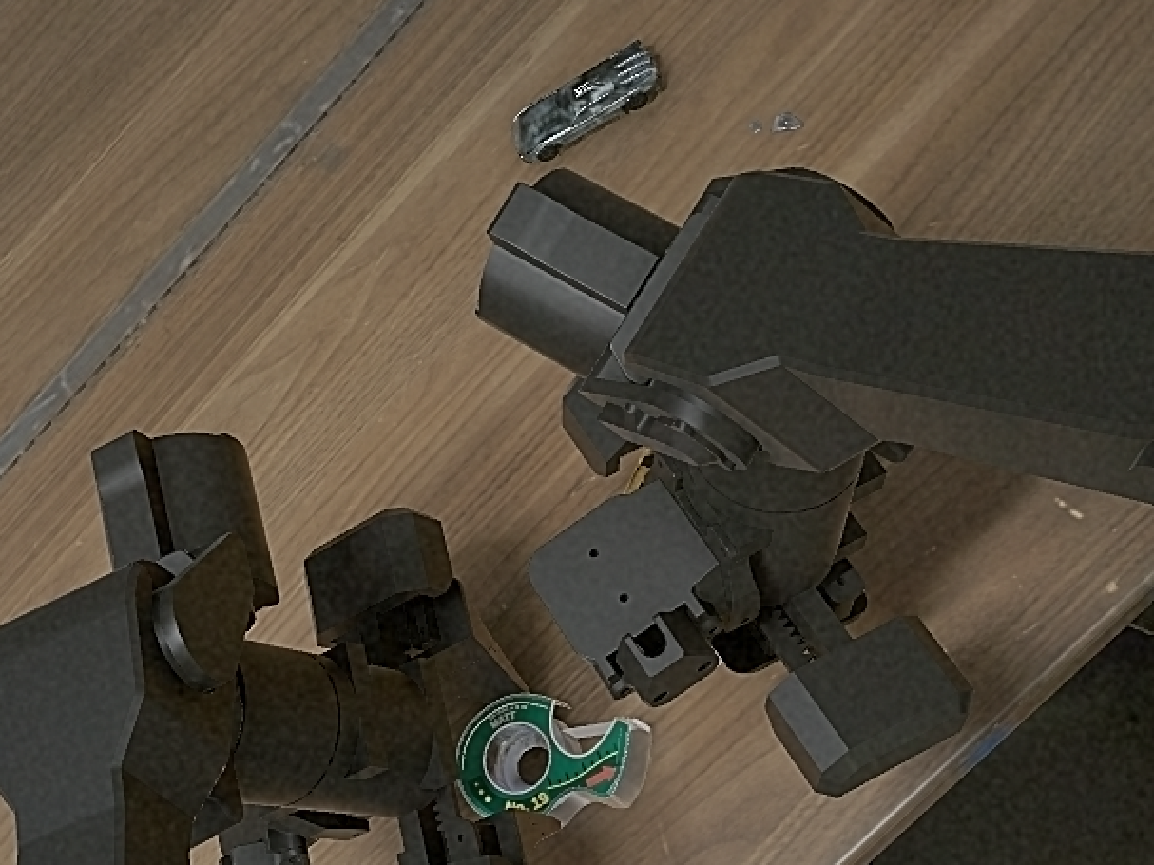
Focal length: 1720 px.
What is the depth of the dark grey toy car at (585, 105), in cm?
80.2
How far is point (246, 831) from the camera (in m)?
0.674
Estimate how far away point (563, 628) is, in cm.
58.7
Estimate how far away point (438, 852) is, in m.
0.653
